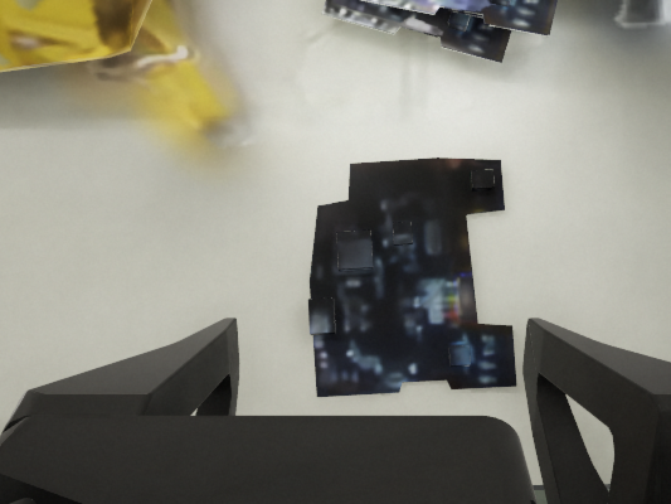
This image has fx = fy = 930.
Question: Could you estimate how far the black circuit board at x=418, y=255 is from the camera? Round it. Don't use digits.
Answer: twenty-four centimetres

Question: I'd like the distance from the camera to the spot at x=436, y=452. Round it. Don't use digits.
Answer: twelve centimetres

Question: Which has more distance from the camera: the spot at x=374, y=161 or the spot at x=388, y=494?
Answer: the spot at x=374, y=161

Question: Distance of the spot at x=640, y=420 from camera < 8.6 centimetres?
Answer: no

